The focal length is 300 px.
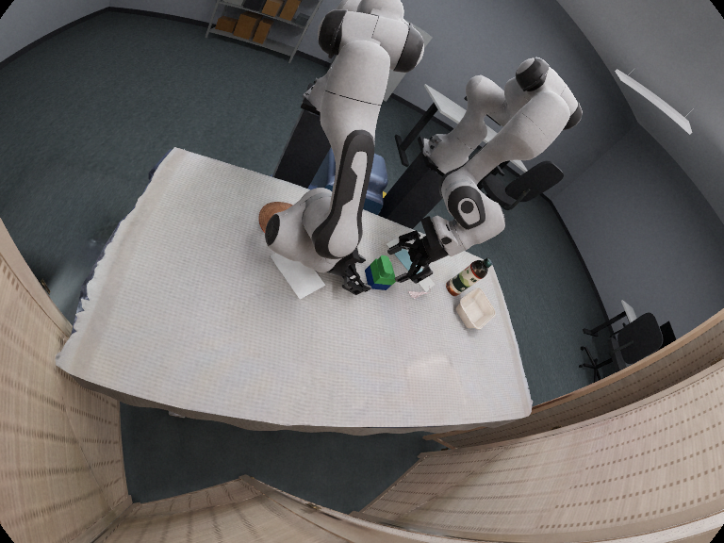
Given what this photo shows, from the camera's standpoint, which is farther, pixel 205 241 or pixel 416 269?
pixel 416 269

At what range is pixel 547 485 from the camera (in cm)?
60.1

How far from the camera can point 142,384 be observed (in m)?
0.452

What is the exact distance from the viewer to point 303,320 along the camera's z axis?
718 mm

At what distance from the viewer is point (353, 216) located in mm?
556

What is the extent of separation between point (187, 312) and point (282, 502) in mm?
457

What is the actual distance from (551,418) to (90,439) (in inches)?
63.05

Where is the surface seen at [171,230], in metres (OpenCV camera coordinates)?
(-0.474, -0.102, 0.648)

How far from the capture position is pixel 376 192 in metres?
1.229

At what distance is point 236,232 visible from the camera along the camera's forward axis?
0.748m

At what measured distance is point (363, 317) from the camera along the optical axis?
814 mm

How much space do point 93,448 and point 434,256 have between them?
108.0 cm

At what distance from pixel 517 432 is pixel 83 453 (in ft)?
5.244

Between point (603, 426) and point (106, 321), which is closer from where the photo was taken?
point (106, 321)

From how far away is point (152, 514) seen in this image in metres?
0.537

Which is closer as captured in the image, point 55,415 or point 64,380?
point 55,415

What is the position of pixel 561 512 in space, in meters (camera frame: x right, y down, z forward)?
(0.487, 0.589, 0.462)
